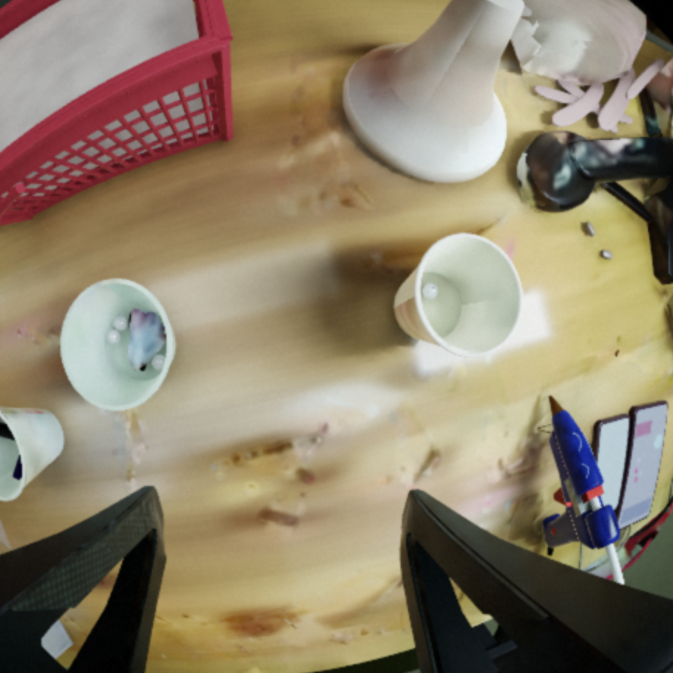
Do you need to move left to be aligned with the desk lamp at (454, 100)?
nope
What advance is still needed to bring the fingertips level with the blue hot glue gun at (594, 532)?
~4.8 cm
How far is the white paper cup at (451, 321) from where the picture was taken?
~26.0 cm
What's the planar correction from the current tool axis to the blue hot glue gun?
21.9 cm to the right / 11.9 cm down
